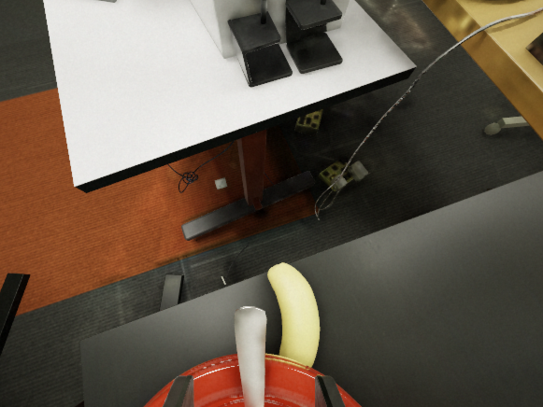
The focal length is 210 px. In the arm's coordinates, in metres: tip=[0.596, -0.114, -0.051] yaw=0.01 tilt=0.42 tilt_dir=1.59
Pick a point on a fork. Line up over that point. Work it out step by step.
Fork: pixel (247, 332)
Going straight down, the gripper lands at: (255, 363)
Error right in the picture ≈ -0.004 m
Error up in the picture ≈ 0.016 m
Picture right, in the arm's axes = (cos(yaw), sin(yaw)) = (cos(0.01), sin(0.01)) = (1.000, 0.010)
Picture up, in the arm's axes = (-sin(yaw), cos(yaw)) = (-0.010, 1.000)
Move = error right × picture right + error up × picture up = -0.004 × (1.000, 0.010) + 0.016 × (-0.010, 1.000) = (-0.004, 0.016) m
Goal = tip + move = (0.596, -0.114) + (-0.004, 0.016) = (0.592, -0.098) m
Distance to move = √((-0.004)² + 0.016²) = 0.016 m
Lined up to begin with (within 0.02 m)? 0.016 < 0.02, so yes
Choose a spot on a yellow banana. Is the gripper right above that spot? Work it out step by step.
Yellow banana: pixel (287, 282)
Going straight down, the gripper lands at: (255, 363)
Error right in the picture ≈ 0.025 m
Error up in the picture ≈ 0.042 m
Picture right, in the arm's axes = (cos(yaw), sin(yaw)) = (cos(0.01), sin(0.01)) = (1.000, 0.010)
Picture up, in the arm's axes = (-sin(yaw), cos(yaw)) = (-0.010, 1.000)
Move = error right × picture right + error up × picture up = 0.025 × (1.000, 0.010) + 0.042 × (-0.010, 1.000) = (0.025, 0.042) m
Goal = tip + move = (0.596, -0.114) + (0.025, 0.042) = (0.621, -0.072) m
Distance to move = √(0.025² + 0.042²) = 0.049 m
Lined up (within 0.02 m)? 0.049 ≥ 0.02, so no
